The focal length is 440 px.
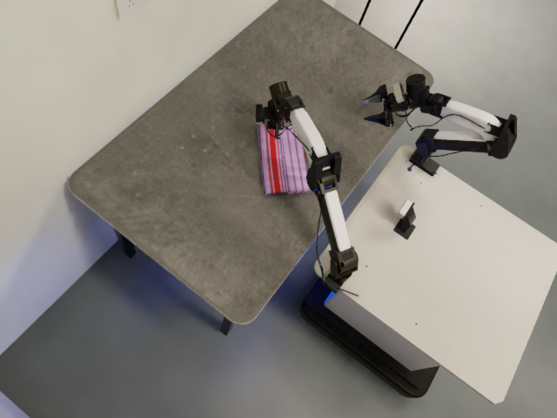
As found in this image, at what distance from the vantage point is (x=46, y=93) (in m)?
1.148

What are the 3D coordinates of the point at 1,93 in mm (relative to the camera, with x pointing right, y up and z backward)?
(-643, 268, -1028)

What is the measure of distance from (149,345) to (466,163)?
2085 mm

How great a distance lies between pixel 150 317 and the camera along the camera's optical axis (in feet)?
6.692

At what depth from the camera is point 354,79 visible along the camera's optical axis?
1849mm

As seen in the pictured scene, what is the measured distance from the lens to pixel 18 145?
1.183 metres

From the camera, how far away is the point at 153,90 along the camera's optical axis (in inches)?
61.93

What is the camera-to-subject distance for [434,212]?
163.5 centimetres

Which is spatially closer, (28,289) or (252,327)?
(28,289)

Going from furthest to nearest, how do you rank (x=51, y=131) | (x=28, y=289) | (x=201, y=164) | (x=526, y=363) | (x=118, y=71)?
(x=526, y=363) > (x=28, y=289) > (x=201, y=164) > (x=118, y=71) > (x=51, y=131)

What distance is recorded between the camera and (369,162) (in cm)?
168.9

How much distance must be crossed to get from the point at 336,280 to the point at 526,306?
68.3 cm

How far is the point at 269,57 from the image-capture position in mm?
1820

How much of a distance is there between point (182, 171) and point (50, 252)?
0.628 meters

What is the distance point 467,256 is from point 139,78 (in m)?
1.284

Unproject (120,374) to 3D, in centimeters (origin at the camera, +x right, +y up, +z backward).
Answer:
(-68.5, -71.6, -192.2)

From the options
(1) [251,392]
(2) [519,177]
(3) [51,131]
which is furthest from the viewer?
(2) [519,177]

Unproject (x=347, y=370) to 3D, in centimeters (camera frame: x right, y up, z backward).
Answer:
(32.7, -76.2, -209.2)

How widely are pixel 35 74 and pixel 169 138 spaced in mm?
551

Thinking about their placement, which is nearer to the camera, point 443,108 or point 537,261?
point 443,108

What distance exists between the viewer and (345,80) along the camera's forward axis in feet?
6.032

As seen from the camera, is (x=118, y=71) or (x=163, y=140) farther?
(x=163, y=140)

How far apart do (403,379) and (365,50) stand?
146.9 cm
